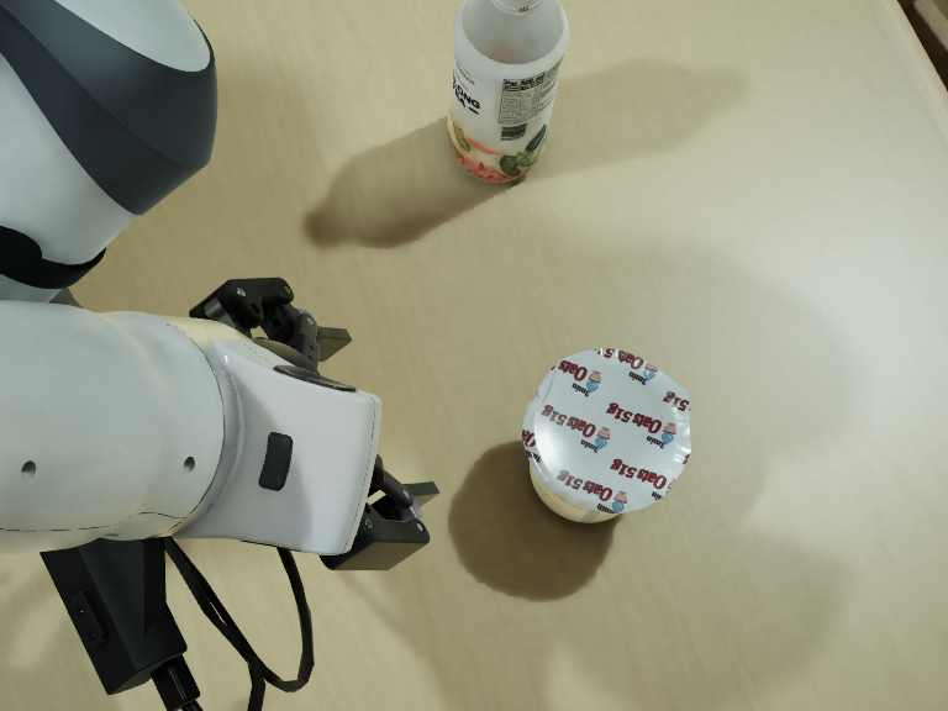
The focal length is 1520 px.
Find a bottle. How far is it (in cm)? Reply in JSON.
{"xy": [514, 140], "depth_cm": 95.0}
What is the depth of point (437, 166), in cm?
101.6
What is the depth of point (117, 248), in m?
0.985
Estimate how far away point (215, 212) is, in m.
0.996
